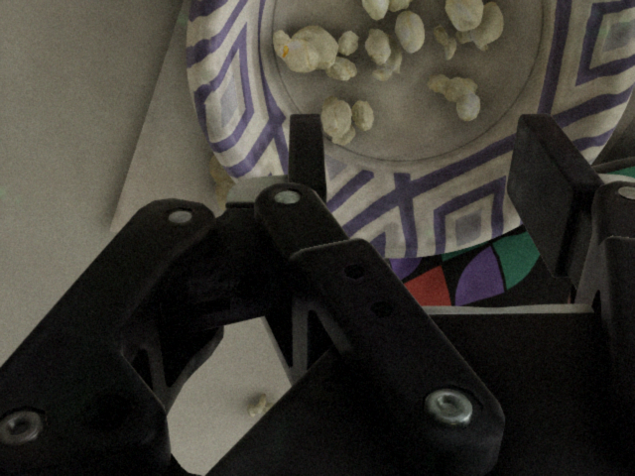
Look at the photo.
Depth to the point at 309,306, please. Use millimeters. 104
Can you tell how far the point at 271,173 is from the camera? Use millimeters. 256
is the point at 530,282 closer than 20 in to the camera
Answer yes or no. Yes
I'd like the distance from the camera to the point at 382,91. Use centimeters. 27.3
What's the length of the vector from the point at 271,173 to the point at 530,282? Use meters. 0.109
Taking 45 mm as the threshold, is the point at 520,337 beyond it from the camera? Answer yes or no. Yes
